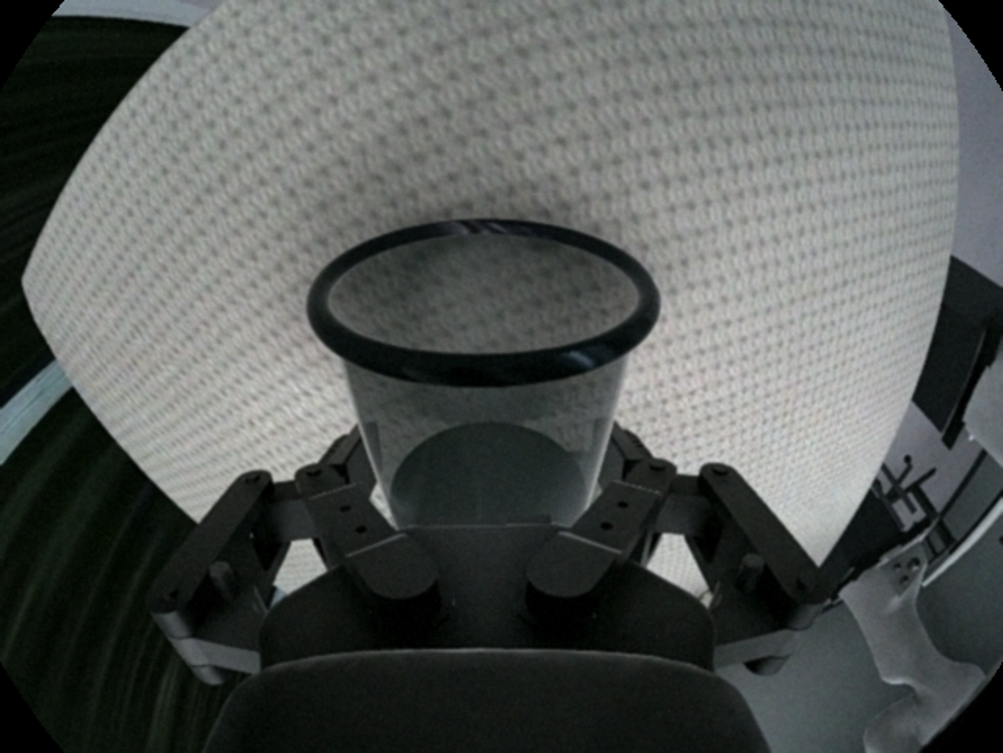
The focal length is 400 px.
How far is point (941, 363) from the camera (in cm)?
23.8
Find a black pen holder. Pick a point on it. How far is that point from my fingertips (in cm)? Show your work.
Where the fingertips would meet: pixel (485, 438), depth ≈ 15.4 cm
Black pen holder: pixel (530, 402), depth ≈ 7.5 cm
Ahead = object depth - fingertip depth = 7.5 - 15.4 = -7.9 cm
Right of the fingertips ≈ 1.2 cm
Down from the fingertips ≈ -1.9 cm
Straight-line distance = √(ahead² + right² + down²) = √((-7.9)² + 1.2² + (-1.9)²) = 8.2 cm
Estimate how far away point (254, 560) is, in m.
0.08
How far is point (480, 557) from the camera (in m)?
0.07
